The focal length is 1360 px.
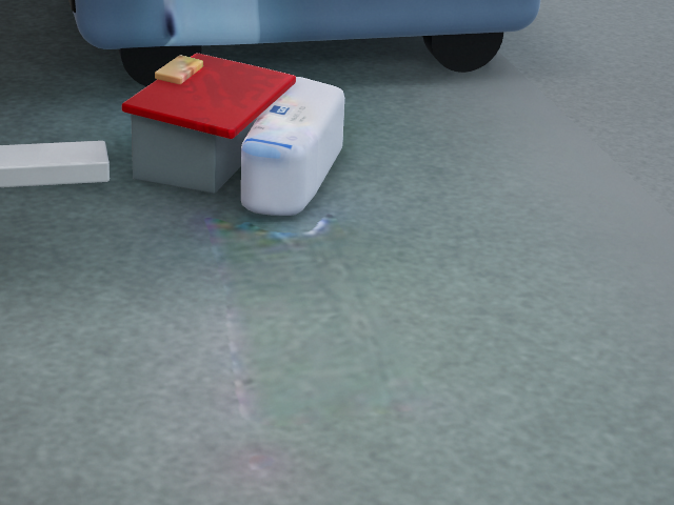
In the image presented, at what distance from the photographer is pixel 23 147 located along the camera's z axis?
1756mm

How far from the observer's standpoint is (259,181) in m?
1.653

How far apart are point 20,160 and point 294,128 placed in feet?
1.150

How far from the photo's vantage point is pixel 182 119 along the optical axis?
5.479ft

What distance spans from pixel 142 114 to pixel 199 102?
7.4cm

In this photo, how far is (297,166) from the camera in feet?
5.394

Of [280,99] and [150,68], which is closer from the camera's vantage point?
[280,99]

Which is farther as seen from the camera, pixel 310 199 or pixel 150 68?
pixel 150 68

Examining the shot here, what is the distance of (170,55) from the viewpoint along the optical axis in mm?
2017

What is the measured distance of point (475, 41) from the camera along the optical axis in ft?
7.011

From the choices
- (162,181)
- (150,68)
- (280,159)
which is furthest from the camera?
(150,68)

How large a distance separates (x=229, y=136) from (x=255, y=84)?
6.22 inches

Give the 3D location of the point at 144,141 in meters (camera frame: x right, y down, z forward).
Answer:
(-0.243, -0.141, 1.724)

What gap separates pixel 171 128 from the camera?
170.4 centimetres

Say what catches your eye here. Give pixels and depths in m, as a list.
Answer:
- red rectangular slab [223, 84]: 1.776 m

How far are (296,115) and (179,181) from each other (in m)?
0.171

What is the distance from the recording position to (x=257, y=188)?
165.8 cm

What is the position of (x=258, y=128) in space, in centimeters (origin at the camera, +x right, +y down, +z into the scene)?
(-9.7, -15.3, 168.2)
